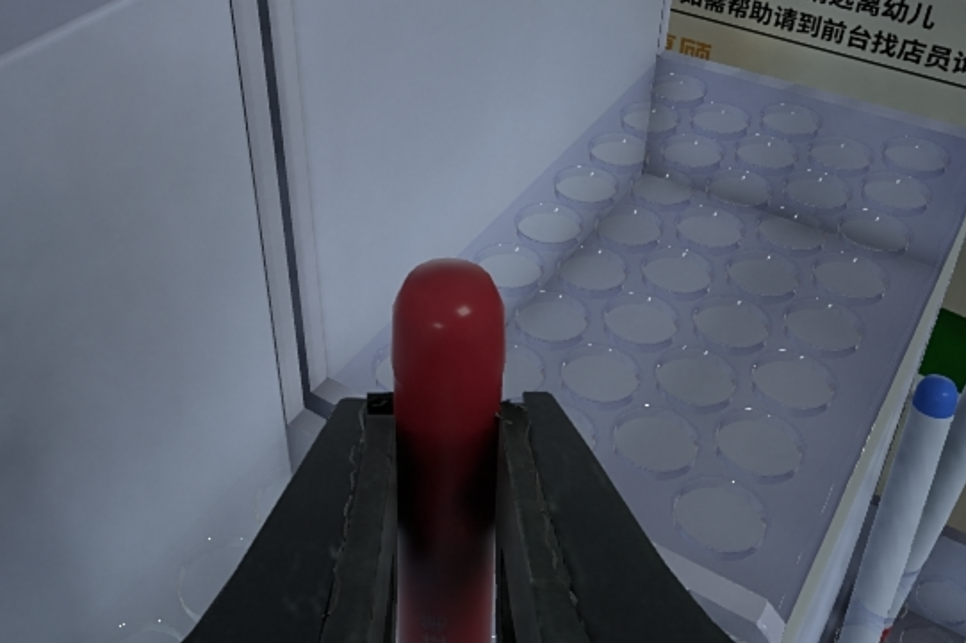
To grasp the blue capped marker located at <931, 426>, the jaws have to slide right.
The along-axis distance from the fingertips to the blue capped marker located at <931, 426> works out to 113 mm.
